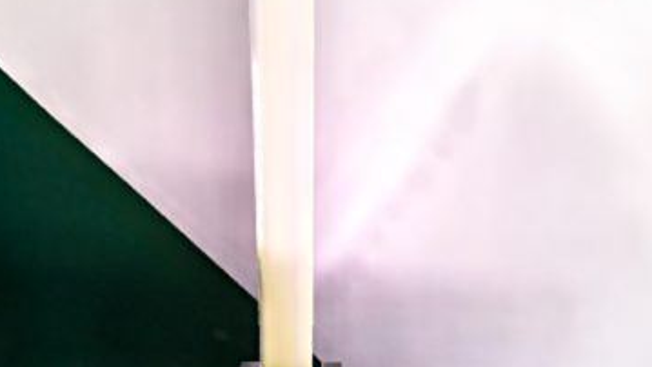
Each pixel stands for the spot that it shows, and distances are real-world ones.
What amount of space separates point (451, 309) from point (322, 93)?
3.27 inches

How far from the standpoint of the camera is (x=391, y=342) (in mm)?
173

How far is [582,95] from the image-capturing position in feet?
0.499

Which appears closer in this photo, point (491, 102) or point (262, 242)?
point (262, 242)

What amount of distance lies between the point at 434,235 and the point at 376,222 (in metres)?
0.019

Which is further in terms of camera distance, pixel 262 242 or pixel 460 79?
pixel 460 79

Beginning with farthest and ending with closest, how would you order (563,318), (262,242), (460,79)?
(563,318) → (460,79) → (262,242)

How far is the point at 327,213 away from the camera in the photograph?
0.160m

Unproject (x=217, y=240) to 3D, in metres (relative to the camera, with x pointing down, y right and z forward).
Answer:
(0.019, -0.035, 0.161)

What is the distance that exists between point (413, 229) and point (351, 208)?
21 millimetres

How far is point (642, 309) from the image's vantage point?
0.171m

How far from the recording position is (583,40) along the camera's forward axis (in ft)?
0.485

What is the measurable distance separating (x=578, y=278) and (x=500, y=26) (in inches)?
3.35

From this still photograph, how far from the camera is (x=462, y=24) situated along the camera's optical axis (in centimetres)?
14.6

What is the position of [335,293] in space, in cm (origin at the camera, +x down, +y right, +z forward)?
(3.6, 0.3, 16.7)

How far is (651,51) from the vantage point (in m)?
0.149

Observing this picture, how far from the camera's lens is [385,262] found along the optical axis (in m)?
0.165
